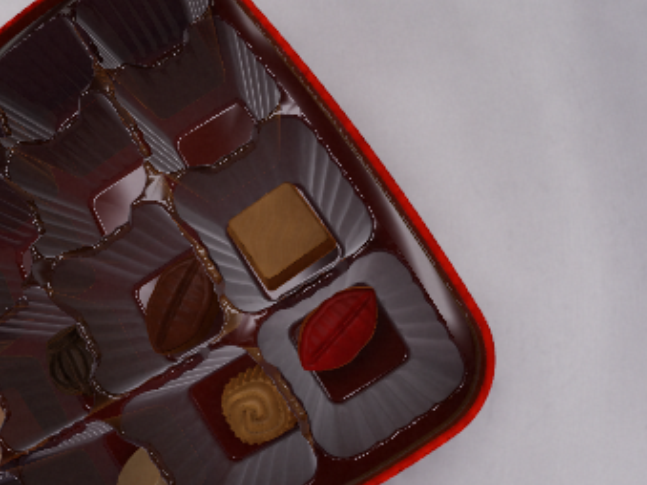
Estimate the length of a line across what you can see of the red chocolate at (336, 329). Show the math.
Real span ≈ 3.4 cm
Edges: (301, 365), (375, 291)
Span in pixels = √((375 - 301)² + (365 - 291)²) = 105 px
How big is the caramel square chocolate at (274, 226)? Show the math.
Real span ≈ 2.8 cm
Edges: (256, 200), (303, 268)
Span in pixels = √((303 - 256)² + (268 - 200)²) = 83 px
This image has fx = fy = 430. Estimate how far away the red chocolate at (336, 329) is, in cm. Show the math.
Depth = focal length · real span / span in pixels = 430 · 3.4 / 105 = 13.9 cm
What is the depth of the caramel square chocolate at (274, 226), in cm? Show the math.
Depth = focal length · real span / span in pixels = 430 · 2.8 / 83 = 14.5 cm
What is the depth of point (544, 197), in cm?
15.0
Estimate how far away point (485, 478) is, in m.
0.134
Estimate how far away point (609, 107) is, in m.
0.154
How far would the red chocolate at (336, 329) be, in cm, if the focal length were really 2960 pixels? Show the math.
Depth = focal length · real span / span in pixels = 2960 · 3.4 / 105 = 95.8 cm
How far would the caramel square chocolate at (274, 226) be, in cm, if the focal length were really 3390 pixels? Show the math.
Depth = focal length · real span / span in pixels = 3390 · 2.8 / 83 = 114.4 cm
